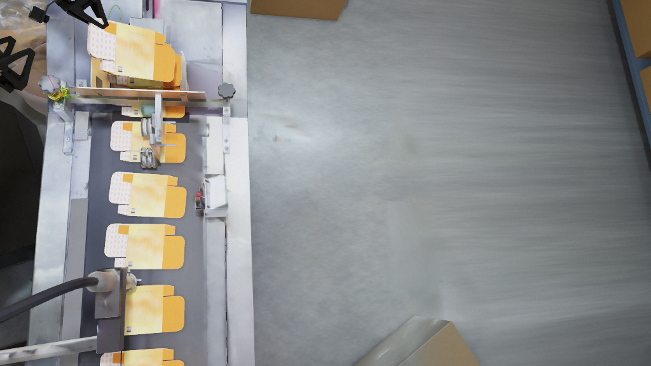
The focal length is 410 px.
The silver metal box located at x=208, y=189 — depth, in centimetres? A rough figure will do.
Answer:
108
Between the silver metal box located at x=208, y=189 and the orange carton blank located at x=131, y=245, how far is it, in centimetres? A rough figure will do.
Answer:
26
camera to pixel x=88, y=147 distance pls
Report lengths in centimetres. A rough figure will do.
Answer:
113
What distance is there between pixel x=160, y=187 and pixel x=128, y=20, in centimetres? A rough figure will do.
Answer:
49
